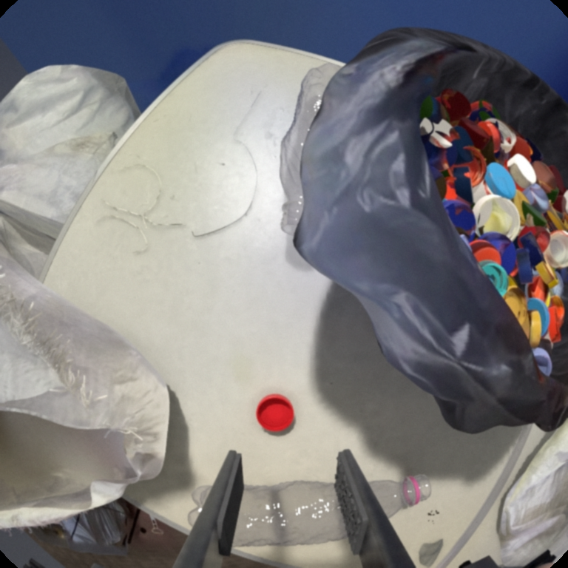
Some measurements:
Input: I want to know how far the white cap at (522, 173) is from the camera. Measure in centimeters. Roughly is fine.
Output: Roughly 14 centimeters.
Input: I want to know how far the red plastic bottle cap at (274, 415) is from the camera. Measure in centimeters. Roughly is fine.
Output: Roughly 21 centimeters.
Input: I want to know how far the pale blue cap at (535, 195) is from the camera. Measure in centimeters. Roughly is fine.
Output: Roughly 14 centimeters.
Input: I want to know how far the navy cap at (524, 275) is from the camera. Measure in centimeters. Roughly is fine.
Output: Roughly 13 centimeters.
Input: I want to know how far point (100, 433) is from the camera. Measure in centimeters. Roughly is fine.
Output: Roughly 19 centimeters.
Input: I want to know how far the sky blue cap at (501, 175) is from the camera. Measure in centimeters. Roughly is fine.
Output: Roughly 14 centimeters.
